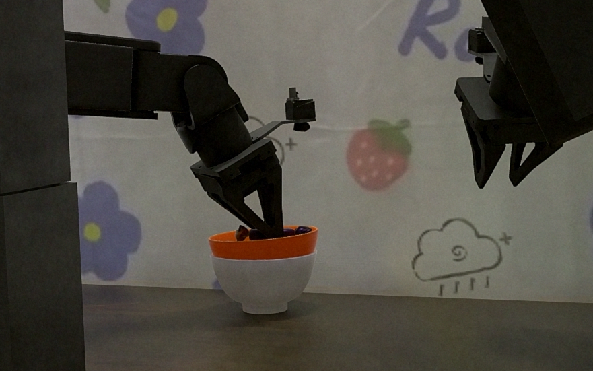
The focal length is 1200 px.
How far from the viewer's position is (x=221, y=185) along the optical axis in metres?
1.206

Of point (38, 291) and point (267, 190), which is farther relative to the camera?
point (267, 190)

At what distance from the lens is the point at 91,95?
1123 millimetres

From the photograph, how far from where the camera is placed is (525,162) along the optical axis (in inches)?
44.06

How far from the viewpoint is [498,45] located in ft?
3.385

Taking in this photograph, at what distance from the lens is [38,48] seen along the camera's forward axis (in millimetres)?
656

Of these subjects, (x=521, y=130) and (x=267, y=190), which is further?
(x=267, y=190)

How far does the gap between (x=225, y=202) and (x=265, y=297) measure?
109 millimetres

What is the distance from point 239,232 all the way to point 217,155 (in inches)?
3.38

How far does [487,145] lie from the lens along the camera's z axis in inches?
42.04

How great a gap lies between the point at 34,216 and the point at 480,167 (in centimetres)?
56.3

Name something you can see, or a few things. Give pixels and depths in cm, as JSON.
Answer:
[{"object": "orange bowl", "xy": [299, 248], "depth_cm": 124.1}, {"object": "white bowl", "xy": [276, 280], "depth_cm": 123.6}]

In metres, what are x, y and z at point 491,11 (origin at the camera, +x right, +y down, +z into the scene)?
(0.114, -0.102, 0.705)

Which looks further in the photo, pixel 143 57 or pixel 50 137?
pixel 143 57

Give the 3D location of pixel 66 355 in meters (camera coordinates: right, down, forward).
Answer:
(-0.130, 0.096, 0.680)

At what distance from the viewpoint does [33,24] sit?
25.67 inches

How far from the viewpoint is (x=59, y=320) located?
2.209 feet

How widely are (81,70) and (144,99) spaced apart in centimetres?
8.1
